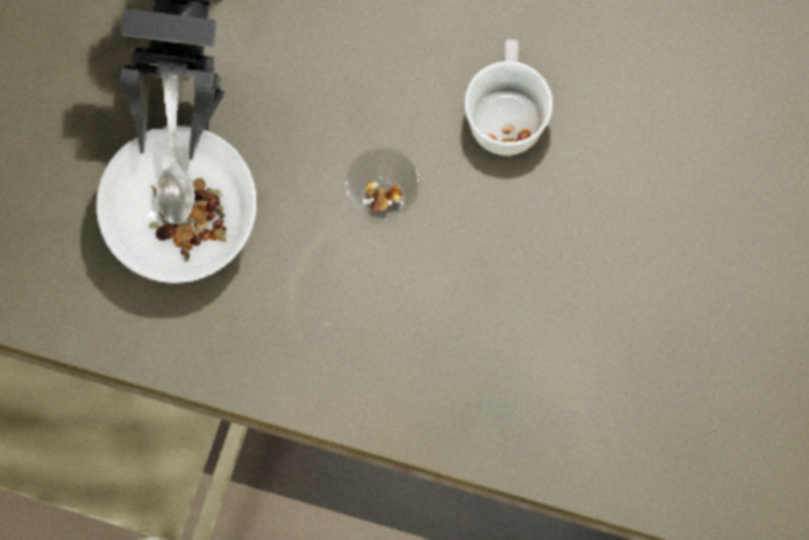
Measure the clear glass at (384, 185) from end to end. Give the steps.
True size ≈ 7.6 cm
Edges: (356, 157), (409, 210)
Size in the image = sqrt((409 - 356)^2 + (210 - 157)^2) = 75 px
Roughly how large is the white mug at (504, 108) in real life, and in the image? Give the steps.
True size ≈ 9.3 cm
Edges: (477, 140), (537, 71)
Size in the image = sqrt((537 - 477)^2 + (140 - 71)^2) = 91 px
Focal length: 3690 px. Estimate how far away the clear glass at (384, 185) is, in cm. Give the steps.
Distance = focal length * true size / size in the image = 3690 * 7.6 / 75 = 373.9 cm
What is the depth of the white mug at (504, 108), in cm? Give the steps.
Distance = focal length * true size / size in the image = 3690 * 9.3 / 91 = 377.1 cm
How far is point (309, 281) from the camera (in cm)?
380.4
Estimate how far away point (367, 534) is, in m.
4.66
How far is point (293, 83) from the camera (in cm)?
385.4
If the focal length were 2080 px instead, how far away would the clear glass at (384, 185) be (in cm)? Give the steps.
Distance = focal length * true size / size in the image = 2080 * 7.6 / 75 = 210.8 cm
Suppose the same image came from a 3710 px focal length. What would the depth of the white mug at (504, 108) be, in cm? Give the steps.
Distance = focal length * true size / size in the image = 3710 * 9.3 / 91 = 379.2 cm
